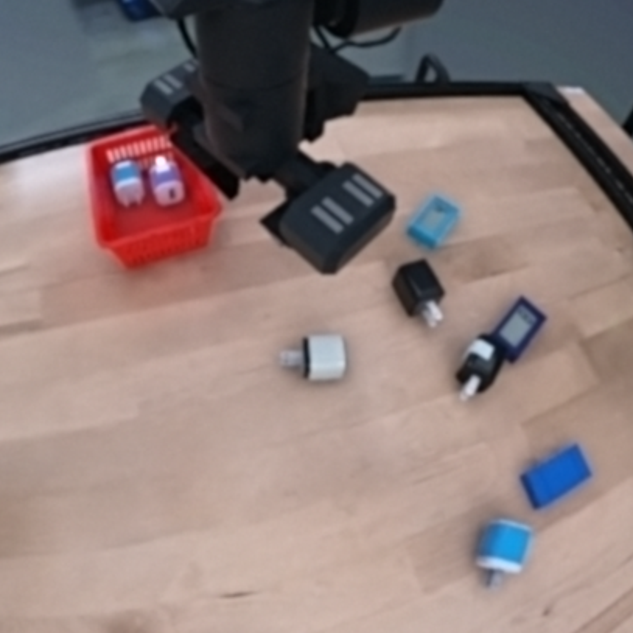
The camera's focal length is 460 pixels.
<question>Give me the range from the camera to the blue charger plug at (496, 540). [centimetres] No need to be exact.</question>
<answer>about 28 cm</answer>
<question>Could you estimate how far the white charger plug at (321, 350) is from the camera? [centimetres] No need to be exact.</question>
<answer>about 34 cm</answer>
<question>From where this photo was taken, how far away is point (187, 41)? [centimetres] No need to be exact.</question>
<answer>about 21 cm</answer>
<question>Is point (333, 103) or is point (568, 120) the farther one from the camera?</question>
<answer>point (568, 120)</answer>
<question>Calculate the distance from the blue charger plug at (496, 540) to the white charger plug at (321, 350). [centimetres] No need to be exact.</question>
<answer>about 19 cm</answer>
